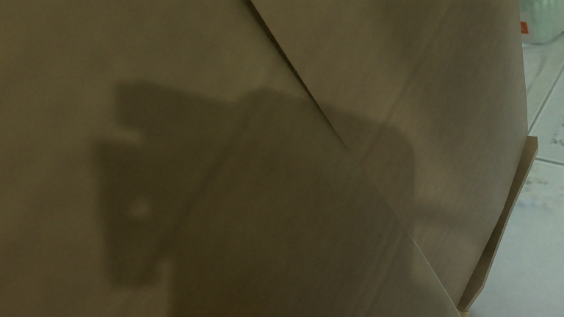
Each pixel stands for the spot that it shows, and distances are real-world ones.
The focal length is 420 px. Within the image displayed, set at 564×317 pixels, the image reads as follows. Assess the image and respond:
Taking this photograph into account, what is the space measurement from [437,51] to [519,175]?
0.379 feet

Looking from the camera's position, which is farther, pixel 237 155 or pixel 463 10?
pixel 463 10

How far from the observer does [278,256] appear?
0.282 feet

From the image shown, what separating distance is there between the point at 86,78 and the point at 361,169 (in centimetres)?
6.8

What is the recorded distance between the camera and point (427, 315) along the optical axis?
0.480ft

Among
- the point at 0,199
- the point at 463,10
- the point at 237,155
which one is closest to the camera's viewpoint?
the point at 0,199

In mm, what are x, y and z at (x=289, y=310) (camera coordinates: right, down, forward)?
(2, 33, 92)

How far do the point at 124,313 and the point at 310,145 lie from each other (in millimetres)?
47

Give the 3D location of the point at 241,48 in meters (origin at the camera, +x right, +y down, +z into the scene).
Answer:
(-0.007, -0.019, 0.071)

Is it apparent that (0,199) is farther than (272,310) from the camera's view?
No

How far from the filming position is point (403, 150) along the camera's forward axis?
0.116m

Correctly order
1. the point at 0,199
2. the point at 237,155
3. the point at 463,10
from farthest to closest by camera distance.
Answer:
the point at 463,10
the point at 237,155
the point at 0,199

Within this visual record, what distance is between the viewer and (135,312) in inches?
2.56

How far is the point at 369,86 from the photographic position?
0.099 metres

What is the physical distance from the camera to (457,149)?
0.140 meters

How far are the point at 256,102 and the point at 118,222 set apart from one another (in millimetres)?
31

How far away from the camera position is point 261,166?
78 millimetres

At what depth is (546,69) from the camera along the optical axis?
1.157 meters

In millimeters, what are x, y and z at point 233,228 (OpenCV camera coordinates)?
(-9, 13, 76)

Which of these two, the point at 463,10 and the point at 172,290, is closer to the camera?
the point at 172,290

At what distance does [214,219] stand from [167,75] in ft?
0.084

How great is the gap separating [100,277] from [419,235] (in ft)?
0.333

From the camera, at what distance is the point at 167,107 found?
2.47 inches
